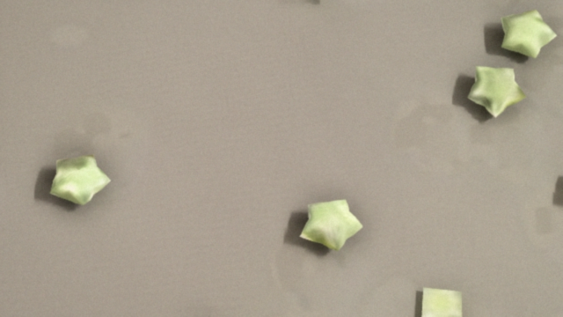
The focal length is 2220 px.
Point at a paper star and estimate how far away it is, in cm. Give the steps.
Location: (342, 223)
Edges: (308, 213), (357, 231)
Size in pixels = sqrt((357 - 308)**2 + (231 - 213)**2) = 52 px
Actual size ~ 1.4 cm
Distance = focal length * actual size / size in pixels = 2220 * 1.4 / 52 = 59.8 cm
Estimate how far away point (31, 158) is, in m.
0.609
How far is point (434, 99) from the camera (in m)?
0.622
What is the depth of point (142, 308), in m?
0.583
